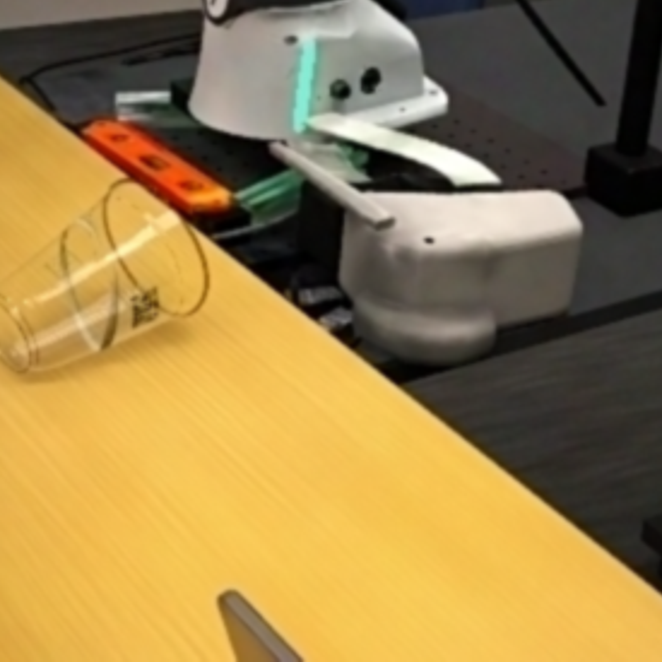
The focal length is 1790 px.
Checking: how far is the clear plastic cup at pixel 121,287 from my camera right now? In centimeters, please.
Relative to the camera, the clear plastic cup at pixel 121,287 sits at a depth of 98.8 cm.
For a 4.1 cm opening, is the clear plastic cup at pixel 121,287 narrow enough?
no
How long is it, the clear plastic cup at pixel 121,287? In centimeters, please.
At its longest, the clear plastic cup at pixel 121,287 measures roughly 12.5 cm.
